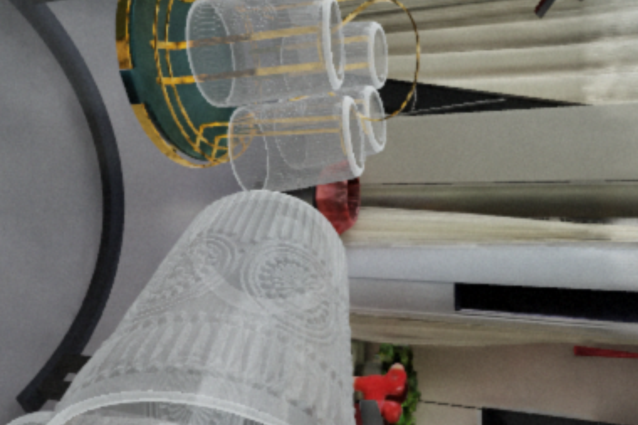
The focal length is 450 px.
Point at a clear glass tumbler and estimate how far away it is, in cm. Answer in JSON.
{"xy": [269, 44], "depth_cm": 29.2}
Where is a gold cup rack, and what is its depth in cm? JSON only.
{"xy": [146, 121], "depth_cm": 36.5}
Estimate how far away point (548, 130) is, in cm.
149.8
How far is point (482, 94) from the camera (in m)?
1.81
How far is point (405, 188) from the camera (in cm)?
159.9
